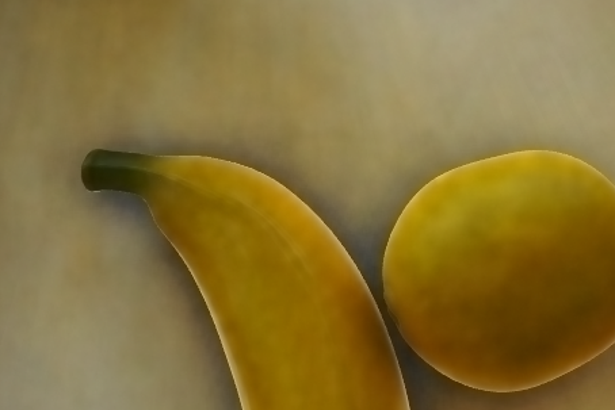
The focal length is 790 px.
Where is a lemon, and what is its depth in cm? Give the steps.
Location: (474, 260)
Edge pixels: (462, 166), (566, 373)
Apparent size = sqrt((566 - 462)^2 + (373 - 166)^2) = 232 px
Physical size: about 5.0 cm
Distance = focal length * physical size / apparent size = 790 * 5.0 / 232 = 17.0 cm
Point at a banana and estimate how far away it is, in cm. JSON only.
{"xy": [301, 315], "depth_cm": 17.4}
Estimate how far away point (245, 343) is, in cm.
17.6
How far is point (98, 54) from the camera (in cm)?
23.3
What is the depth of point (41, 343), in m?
0.210
